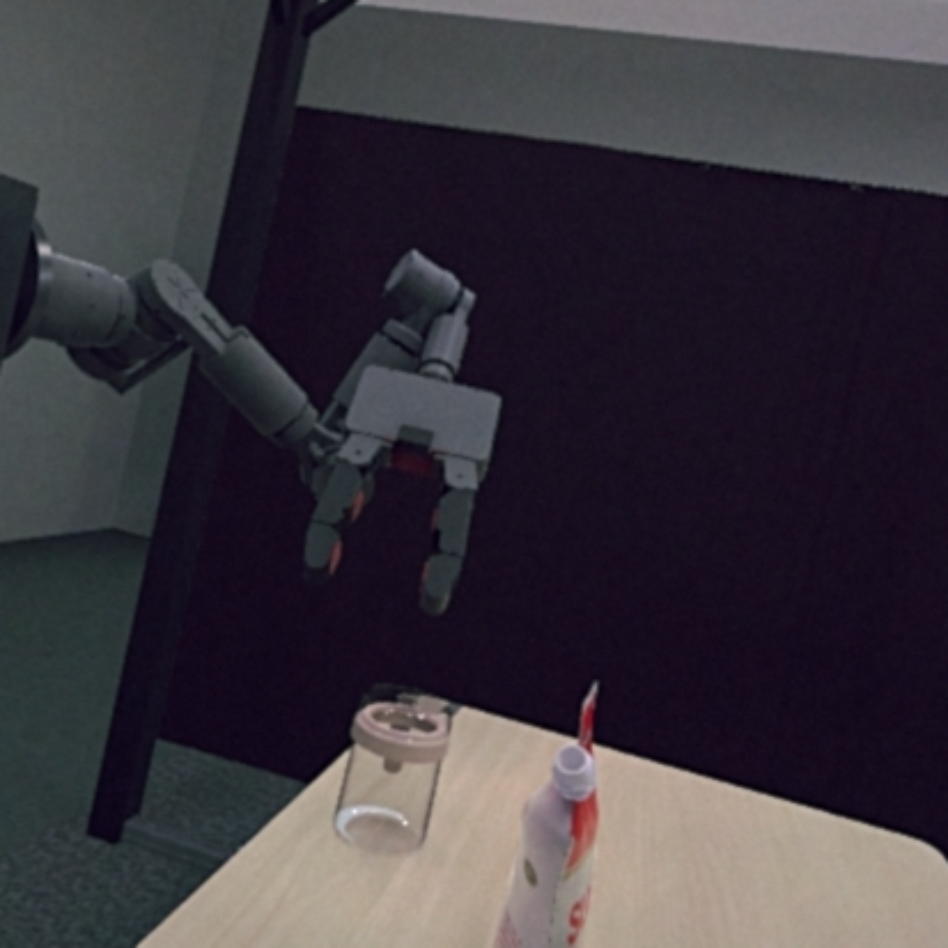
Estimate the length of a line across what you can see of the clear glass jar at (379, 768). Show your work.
Actual size ≈ 7.3 cm
Endpoints: (347, 762), (438, 781)
Size in pixels = √((438 - 347)² + (781 - 762)²) = 93 px
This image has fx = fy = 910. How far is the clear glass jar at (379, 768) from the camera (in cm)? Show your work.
Distance = focal length × actual size / size in pixels = 910 × 7.3 / 93 = 71.4 cm
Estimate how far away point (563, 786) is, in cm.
44.2
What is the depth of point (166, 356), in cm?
111.4
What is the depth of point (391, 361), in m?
1.227
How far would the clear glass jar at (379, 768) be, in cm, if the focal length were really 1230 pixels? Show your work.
Distance = focal length × actual size / size in pixels = 1230 × 7.3 / 93 = 96.5 cm
